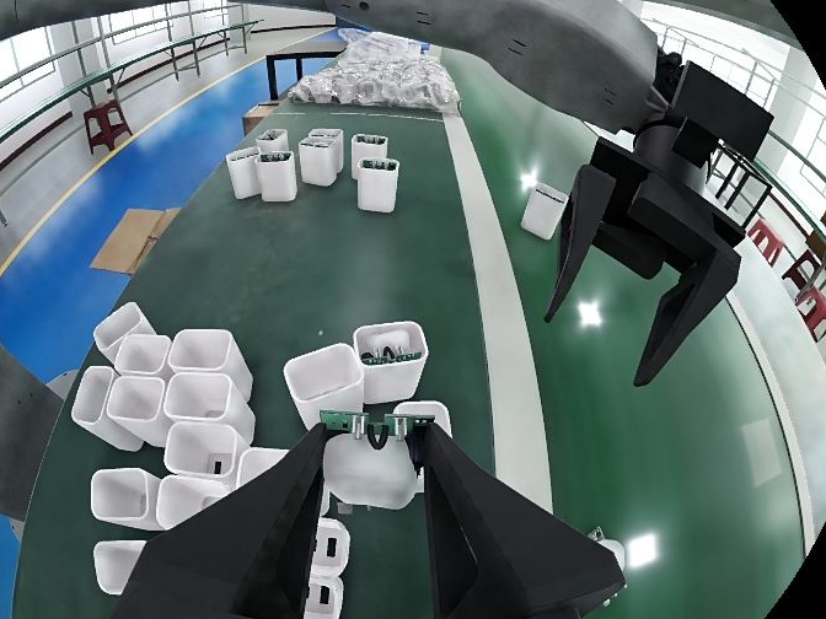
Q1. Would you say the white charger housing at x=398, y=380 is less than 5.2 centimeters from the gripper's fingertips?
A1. no

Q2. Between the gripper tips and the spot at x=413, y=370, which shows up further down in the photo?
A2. the gripper tips

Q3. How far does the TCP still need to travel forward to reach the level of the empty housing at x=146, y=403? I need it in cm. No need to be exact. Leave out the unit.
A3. 7

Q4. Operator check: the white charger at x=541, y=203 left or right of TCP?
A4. right

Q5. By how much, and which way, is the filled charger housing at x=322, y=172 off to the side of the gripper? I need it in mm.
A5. left by 70

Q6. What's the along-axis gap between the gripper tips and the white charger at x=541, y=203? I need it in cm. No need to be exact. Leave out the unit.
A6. 28

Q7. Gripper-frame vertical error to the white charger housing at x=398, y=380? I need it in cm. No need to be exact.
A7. down by 4

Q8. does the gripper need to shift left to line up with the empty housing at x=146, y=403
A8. yes

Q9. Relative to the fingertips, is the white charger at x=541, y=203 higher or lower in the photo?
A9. higher

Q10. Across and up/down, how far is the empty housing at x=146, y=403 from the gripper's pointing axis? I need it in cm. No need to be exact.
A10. left by 16; down by 6

